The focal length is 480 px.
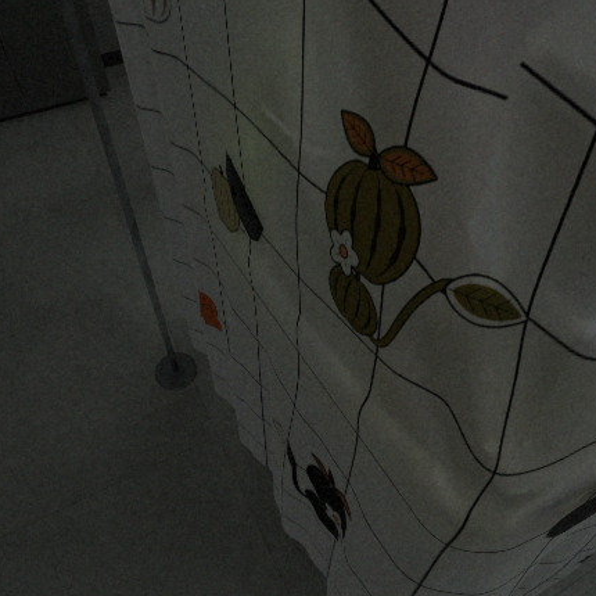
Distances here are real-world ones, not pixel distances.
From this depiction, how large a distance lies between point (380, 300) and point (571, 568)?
0.592 m

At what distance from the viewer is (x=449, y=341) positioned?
1.090 ft

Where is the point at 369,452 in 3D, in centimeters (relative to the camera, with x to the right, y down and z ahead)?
(6.7, 14.9, 49.1)

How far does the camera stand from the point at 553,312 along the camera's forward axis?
0.894ft

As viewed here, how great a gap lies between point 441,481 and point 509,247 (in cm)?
20.9

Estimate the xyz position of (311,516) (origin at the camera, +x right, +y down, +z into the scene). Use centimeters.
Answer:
(1.7, 35.3, 81.4)

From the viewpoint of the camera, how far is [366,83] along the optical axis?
0.299 m

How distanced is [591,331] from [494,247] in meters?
0.063

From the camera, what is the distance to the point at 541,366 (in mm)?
296

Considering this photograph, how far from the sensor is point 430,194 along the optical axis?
0.968ft

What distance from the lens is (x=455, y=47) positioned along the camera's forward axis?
25.7cm

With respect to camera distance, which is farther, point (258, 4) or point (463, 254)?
point (258, 4)

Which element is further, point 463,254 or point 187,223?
point 187,223

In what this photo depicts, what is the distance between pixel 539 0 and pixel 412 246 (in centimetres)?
14.4

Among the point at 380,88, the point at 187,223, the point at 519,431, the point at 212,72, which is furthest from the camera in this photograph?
the point at 187,223

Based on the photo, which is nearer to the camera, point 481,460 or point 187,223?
point 481,460

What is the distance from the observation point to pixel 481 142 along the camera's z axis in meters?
0.264

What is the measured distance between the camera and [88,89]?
2.345ft

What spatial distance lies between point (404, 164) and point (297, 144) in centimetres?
10.8

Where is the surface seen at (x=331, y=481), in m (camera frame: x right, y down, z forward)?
(0.040, 0.234, 0.643)

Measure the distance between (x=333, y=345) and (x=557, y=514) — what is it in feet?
0.712

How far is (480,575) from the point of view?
479 mm

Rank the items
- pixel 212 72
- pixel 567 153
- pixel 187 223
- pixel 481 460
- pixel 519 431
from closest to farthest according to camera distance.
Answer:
1. pixel 567 153
2. pixel 519 431
3. pixel 481 460
4. pixel 212 72
5. pixel 187 223
